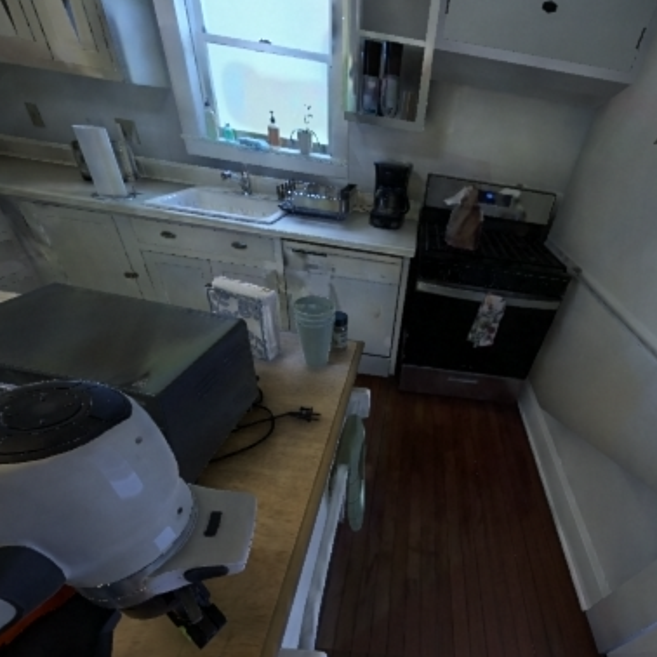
The estimated depth of the dish rack @ column 325, row 207 from the camera is 1.86 m.
From the viewpoint of this photo, pixel column 645, row 284 is 0.94 m away.
Pixel column 527, row 350 is at a depth of 1.59 m.
As the crow flies, pixel column 649, row 404 to the dish rack @ column 325, row 207 is 1.72 m.
From the camera's viewpoint, the farther of pixel column 649, row 404 and pixel column 18, row 518 is pixel column 649, row 404.
The estimated distance from pixel column 355, row 235 to pixel column 315, row 371 is 1.08 m.
The distance between the lens and pixel column 186, row 221 is 1.82 m.
Pixel column 355, row 235 lies at roughly 1.71 m from the camera.
